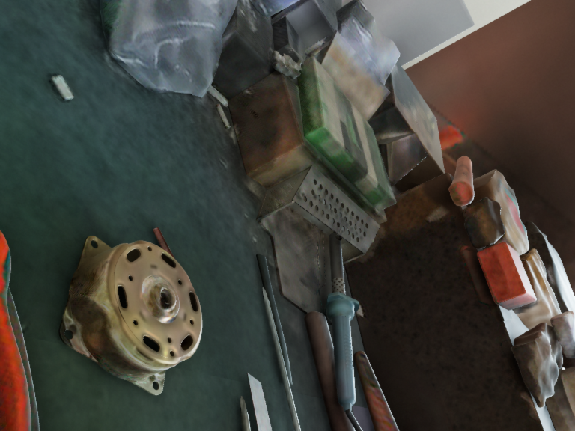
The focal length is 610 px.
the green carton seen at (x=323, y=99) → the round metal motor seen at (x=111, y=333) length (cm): 34.9
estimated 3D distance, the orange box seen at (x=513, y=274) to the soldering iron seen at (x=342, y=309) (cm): 16.7
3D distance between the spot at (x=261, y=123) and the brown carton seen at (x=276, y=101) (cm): 2.6
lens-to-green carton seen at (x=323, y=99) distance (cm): 60.0
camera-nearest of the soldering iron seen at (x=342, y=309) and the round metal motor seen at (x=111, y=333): round metal motor
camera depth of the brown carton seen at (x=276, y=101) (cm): 59.6
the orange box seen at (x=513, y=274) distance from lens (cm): 58.2
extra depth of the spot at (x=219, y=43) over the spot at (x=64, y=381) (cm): 24.8
